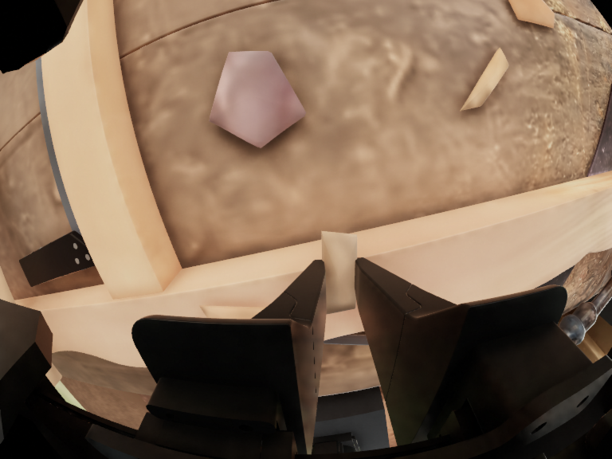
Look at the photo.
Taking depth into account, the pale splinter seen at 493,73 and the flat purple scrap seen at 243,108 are 0.147 meters apart.
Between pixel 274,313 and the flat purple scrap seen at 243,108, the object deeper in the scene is the flat purple scrap seen at 243,108.
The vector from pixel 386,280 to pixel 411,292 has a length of 0.012 meters.
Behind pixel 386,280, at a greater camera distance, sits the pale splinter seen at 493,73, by 0.034 meters.
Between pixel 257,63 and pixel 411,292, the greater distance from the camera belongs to pixel 257,63.
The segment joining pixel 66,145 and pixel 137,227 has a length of 0.068 meters.
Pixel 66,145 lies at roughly 0.104 meters from the camera.
